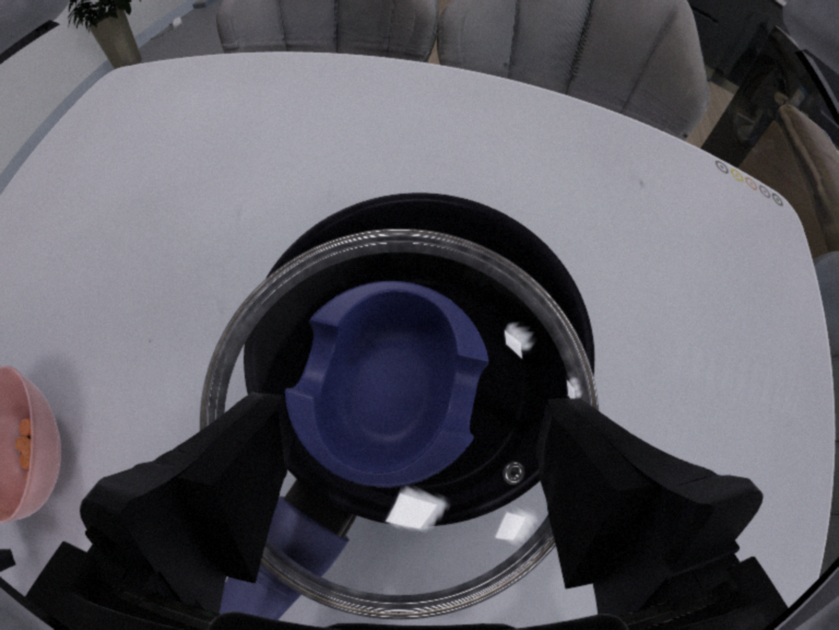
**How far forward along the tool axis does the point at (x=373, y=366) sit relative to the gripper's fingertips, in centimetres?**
0.5 centimetres or so.

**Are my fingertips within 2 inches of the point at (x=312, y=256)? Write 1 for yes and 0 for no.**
0

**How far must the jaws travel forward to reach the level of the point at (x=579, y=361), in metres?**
It's 0.032 metres.

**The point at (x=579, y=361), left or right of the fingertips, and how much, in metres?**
Should be 0.069 metres right.

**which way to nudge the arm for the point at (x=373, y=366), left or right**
Easy: left.

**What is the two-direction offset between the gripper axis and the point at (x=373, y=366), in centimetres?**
Go 1.3 centimetres left and 1.9 centimetres up.

